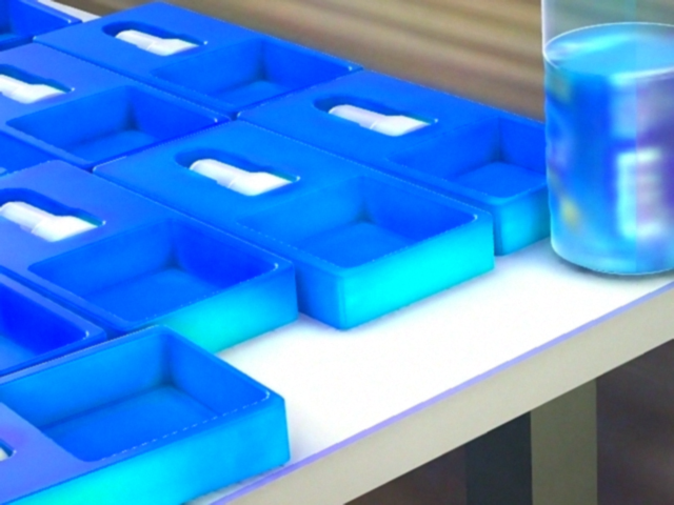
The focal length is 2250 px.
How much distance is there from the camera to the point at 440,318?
837 mm

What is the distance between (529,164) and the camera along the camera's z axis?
963mm

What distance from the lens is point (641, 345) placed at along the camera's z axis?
2.807 feet

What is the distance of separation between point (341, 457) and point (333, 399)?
3.0cm

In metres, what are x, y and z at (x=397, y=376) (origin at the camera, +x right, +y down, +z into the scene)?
(0.021, 0.044, 0.796)

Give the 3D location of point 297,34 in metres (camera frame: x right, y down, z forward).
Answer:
(-0.019, -0.106, 1.096)

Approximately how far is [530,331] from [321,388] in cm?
8.5

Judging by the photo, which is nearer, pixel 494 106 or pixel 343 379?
pixel 343 379

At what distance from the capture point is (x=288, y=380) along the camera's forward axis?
79.7 centimetres

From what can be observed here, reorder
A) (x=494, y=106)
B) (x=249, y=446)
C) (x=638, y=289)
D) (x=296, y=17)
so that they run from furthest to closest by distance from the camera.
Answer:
(x=296, y=17)
(x=494, y=106)
(x=638, y=289)
(x=249, y=446)

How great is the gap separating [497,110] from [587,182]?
13.3 centimetres

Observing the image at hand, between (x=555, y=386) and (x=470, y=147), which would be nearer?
(x=555, y=386)

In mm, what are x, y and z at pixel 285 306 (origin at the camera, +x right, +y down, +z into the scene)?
(-19, 20, 836)

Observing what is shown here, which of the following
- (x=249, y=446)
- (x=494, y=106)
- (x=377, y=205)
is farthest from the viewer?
(x=494, y=106)

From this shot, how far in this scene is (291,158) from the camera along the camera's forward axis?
3.065 feet

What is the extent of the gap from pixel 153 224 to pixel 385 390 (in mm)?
142

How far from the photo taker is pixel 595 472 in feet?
3.181

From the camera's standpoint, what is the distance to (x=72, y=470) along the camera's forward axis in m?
0.697

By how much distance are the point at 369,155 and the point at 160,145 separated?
0.092 m

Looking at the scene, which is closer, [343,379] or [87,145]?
[343,379]

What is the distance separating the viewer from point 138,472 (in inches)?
27.79

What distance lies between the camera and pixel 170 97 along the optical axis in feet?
3.322

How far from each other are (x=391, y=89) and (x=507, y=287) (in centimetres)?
17.5
